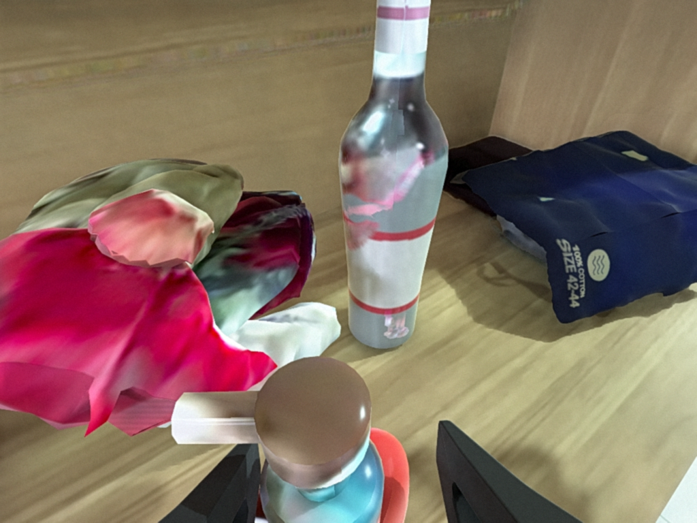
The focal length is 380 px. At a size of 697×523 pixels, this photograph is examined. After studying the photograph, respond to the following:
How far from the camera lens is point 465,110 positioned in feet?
2.06

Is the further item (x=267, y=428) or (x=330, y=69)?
(x=330, y=69)

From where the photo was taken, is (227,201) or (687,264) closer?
(227,201)

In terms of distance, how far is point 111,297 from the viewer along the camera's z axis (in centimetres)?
13.9

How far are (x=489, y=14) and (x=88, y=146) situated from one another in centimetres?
54.7

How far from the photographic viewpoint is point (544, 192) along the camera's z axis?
42.6cm

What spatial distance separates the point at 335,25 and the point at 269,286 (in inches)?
14.06

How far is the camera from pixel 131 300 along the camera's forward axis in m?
0.14

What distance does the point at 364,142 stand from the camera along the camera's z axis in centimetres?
24.0

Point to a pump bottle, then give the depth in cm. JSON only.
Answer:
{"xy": [302, 408], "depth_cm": 6.9}

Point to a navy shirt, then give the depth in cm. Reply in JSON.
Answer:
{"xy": [600, 231], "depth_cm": 36.0}

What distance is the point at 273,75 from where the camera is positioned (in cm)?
40.8

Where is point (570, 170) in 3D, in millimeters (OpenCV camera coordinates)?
(258, -106, 442)

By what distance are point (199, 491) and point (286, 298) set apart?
14.7cm

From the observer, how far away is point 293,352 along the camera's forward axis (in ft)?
0.61

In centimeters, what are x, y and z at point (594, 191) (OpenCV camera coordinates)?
(26.5, -7.6, 41.0)

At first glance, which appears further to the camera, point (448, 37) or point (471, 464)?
point (448, 37)

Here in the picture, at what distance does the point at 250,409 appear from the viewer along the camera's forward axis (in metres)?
0.07

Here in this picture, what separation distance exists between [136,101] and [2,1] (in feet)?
0.33
